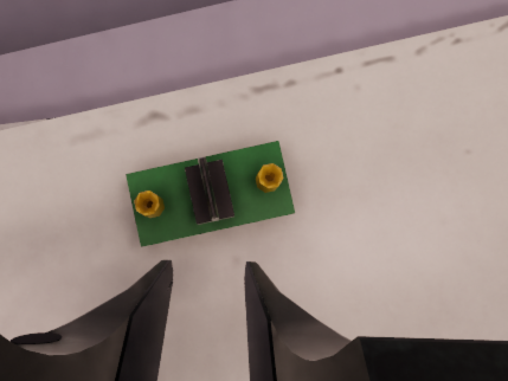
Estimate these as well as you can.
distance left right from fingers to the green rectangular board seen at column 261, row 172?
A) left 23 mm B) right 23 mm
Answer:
B
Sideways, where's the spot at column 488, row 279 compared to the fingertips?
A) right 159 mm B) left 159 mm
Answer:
A
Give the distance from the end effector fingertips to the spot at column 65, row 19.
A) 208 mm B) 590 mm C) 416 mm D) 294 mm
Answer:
A
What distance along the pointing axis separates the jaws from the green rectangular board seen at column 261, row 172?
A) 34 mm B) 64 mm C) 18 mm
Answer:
B
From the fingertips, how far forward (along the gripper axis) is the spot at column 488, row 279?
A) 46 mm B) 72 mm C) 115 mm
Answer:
A
